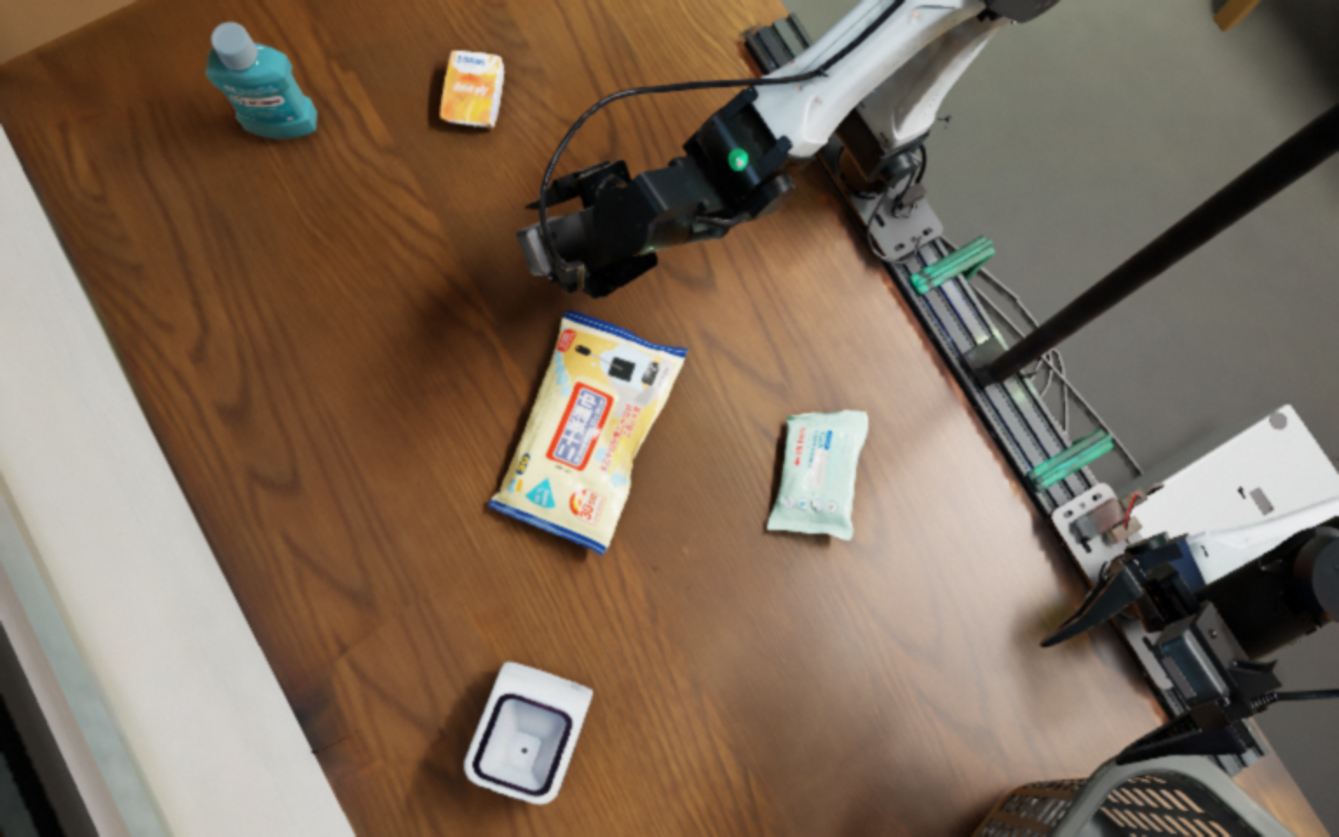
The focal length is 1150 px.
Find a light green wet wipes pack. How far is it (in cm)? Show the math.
Location: (832, 447)
Edge pixels: (809, 533), (827, 413)
Span in pixels = √((827 - 809)² + (533 - 413)²) = 121 px
Actual span ≈ 12.4 cm
Distance = focal length · actual span / span in pixels = 1150 · 12.4 / 121 = 117.9 cm
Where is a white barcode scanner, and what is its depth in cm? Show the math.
Location: (536, 743)
Edge pixels: (505, 794), (548, 673)
Span in pixels = √((548 - 505)² + (794 - 673)²) = 128 px
Actual span ≈ 12.0 cm
Distance = focal length · actual span / span in pixels = 1150 · 12.0 / 128 = 107.8 cm
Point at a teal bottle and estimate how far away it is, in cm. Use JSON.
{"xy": [281, 115], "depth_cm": 117.0}
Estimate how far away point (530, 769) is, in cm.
105.8
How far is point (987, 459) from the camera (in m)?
1.186
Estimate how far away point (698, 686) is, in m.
1.127
